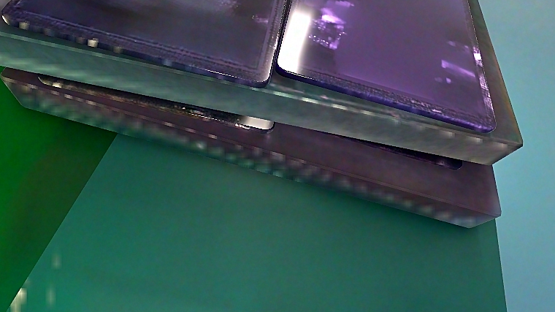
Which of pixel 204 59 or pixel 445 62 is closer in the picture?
pixel 204 59

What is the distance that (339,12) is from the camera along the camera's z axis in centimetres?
25.2

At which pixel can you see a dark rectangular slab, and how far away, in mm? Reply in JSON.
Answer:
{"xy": [266, 126], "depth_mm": 236}

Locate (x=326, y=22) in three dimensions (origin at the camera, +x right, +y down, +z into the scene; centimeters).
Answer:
(3.7, -10.1, 24.2)

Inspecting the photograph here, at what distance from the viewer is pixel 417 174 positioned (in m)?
0.253

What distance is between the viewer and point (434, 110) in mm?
219

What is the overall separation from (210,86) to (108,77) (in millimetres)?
68

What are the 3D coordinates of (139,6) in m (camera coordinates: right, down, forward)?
(-0.091, -0.098, 0.211)

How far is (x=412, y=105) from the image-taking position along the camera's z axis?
0.217 meters

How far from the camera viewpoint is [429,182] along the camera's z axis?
0.251m

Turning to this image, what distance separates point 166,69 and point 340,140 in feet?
0.448

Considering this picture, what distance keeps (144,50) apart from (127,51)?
0.010 metres

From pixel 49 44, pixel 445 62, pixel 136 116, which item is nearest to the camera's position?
pixel 49 44

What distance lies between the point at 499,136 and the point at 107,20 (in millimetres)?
276

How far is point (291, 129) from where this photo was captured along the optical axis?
0.249 metres

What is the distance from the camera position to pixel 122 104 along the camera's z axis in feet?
0.750

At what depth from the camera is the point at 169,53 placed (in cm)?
19.7

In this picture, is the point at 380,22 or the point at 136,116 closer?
the point at 136,116
